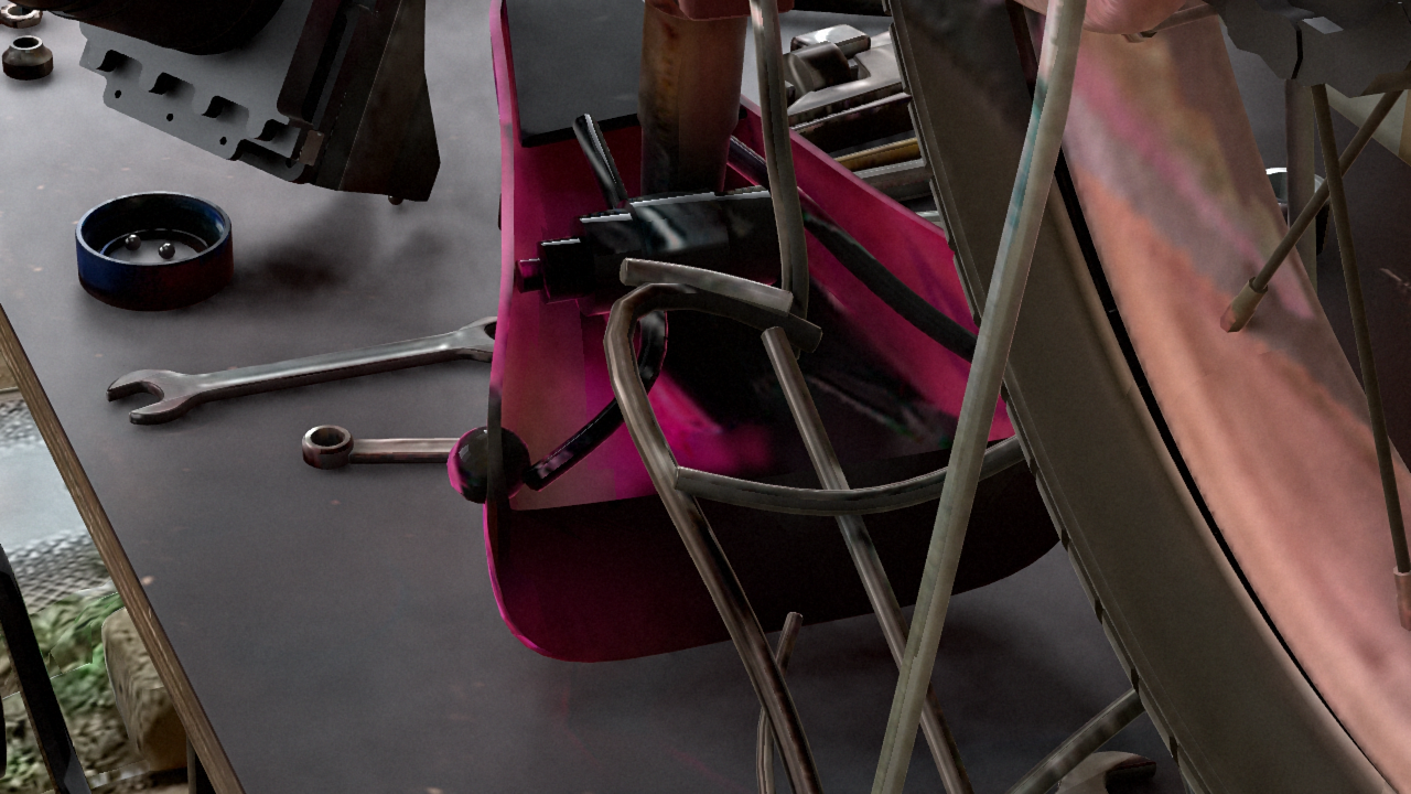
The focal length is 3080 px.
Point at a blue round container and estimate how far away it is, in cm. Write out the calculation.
Location: (169, 287)
Edge pixels: (77, 257), (232, 245)
Apparent size = √((232 - 77)² + (257 - 245)²) = 155 px
Physical size ≈ 4.2 cm
Distance from the camera = focal length × physical size / apparent size = 3080 × 4.2 / 155 = 83.5 cm
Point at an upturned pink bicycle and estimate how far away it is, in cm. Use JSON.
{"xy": [1195, 457], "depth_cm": 48.1}
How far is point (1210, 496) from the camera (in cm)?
47.8
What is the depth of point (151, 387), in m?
0.81
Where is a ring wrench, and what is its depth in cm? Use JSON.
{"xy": [333, 446], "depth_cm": 78.0}
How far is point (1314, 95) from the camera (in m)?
0.41
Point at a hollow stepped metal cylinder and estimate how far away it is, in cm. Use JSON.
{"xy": [32, 64], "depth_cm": 95.7}
